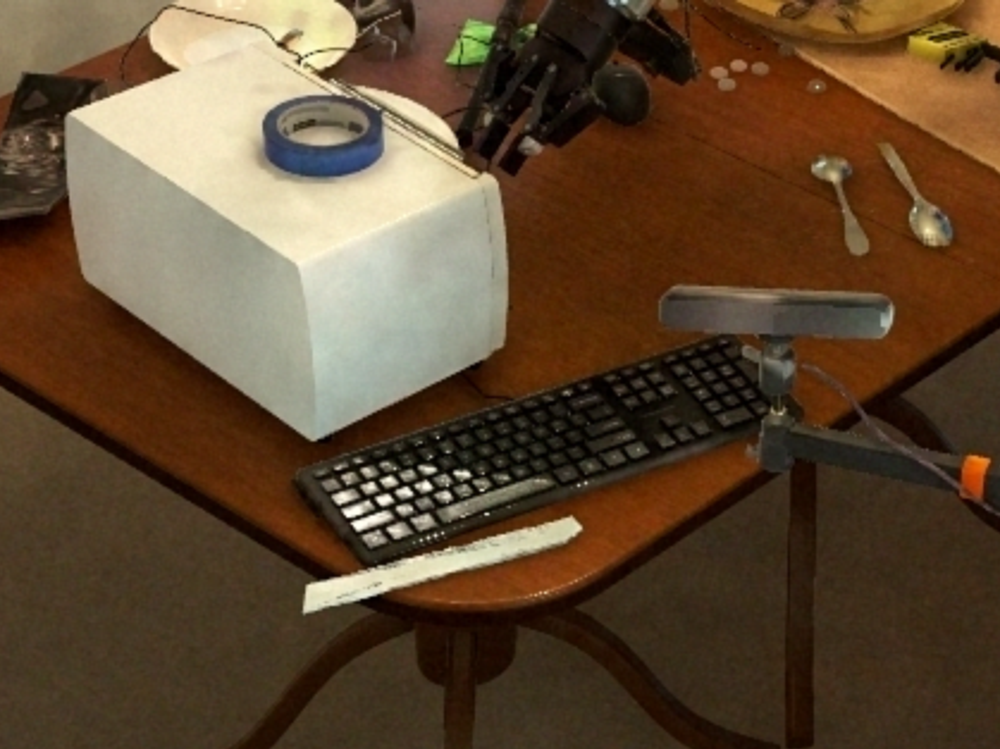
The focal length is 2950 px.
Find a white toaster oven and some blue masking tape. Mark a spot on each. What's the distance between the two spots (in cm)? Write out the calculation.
White toaster oven: pixel (180, 223), depth ≈ 262.6 cm
Blue masking tape: pixel (273, 141), depth ≈ 262.0 cm
Offset across the image ≈ 11.0 cm
Depth offset = 262.6 − 262.0 = 0.6 cm
Straight-line distance = √(offset across the image² + depth offset²) = √(11.0² + 0.6²) = 11.0 cm
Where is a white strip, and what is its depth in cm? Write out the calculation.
Location: (428, 566)
Edges: (305, 599), (582, 527)
Apparent size = √((582 − 305)² + (599 − 527)²) = 286 px
True size ≈ 24.9 cm
Depth = focal length × true size ÷ apparent size = 2950 × 24.9 ÷ 286 = 256.8 cm
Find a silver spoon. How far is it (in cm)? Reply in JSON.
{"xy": [929, 227], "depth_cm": 296.0}
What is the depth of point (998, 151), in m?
3.109
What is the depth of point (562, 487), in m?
2.594
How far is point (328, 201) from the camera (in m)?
2.590
